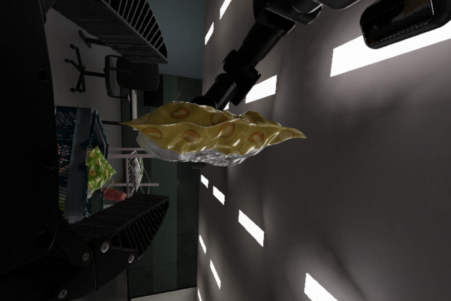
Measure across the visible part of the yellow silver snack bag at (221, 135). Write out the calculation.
True size ≈ 16.4 cm
Opposite edges: (130, 126), (281, 142)
Size in pixels = √((281 - 130)² + (142 - 126)²) = 152 px
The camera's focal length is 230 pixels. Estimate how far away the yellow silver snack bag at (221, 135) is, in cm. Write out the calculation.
Depth = focal length × true size / size in pixels = 230 × 16.4 / 152 = 24.8 cm
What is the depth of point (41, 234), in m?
0.07
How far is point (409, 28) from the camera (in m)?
0.38
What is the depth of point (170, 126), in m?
0.22
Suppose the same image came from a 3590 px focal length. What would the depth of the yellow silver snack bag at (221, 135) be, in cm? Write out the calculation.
Depth = focal length × true size / size in pixels = 3590 × 16.4 / 152 = 387.3 cm
